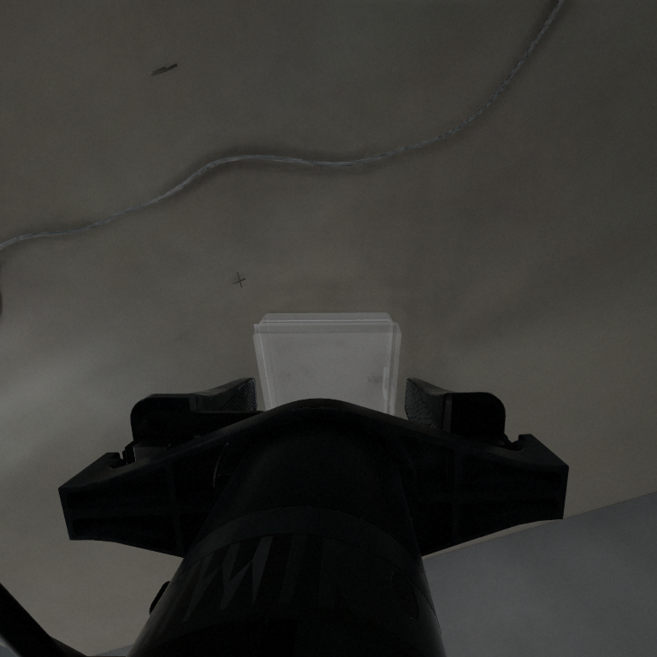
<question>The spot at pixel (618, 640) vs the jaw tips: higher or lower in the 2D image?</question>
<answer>Lower</answer>
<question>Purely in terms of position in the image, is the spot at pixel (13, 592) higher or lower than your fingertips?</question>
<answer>Lower</answer>
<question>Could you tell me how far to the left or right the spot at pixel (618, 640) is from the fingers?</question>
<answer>22.9 cm to the right</answer>
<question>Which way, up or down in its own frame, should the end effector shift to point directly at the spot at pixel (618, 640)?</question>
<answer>Down</answer>
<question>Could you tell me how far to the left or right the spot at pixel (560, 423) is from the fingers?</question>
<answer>19.3 cm to the right</answer>
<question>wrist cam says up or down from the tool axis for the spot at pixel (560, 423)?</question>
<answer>Down</answer>
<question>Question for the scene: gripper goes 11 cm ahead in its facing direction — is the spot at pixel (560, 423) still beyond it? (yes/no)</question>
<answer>No</answer>
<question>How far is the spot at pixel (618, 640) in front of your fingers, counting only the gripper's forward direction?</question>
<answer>0.9 cm</answer>
